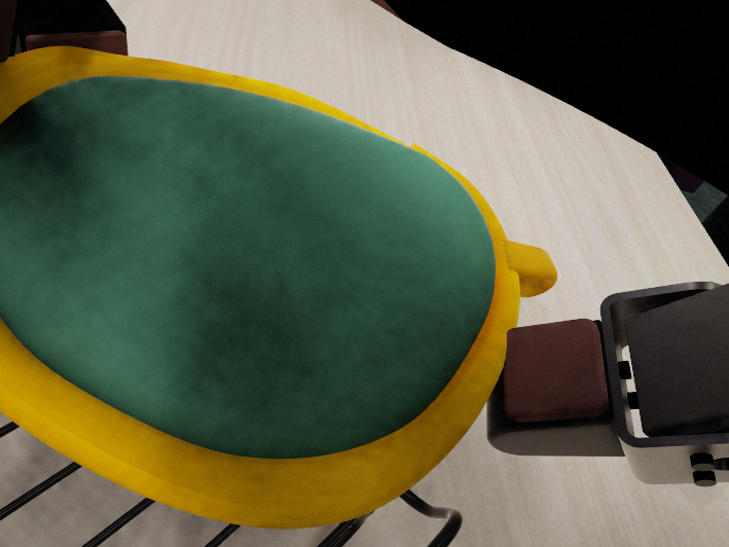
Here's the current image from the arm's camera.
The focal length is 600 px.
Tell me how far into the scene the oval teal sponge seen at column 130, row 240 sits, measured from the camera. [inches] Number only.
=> 3.9
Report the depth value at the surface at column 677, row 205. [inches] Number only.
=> 15.4
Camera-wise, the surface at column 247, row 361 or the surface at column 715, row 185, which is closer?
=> surface at column 715, row 185
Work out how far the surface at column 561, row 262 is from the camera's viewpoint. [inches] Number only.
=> 12.3
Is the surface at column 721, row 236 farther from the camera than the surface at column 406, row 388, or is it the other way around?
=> surface at column 721, row 236
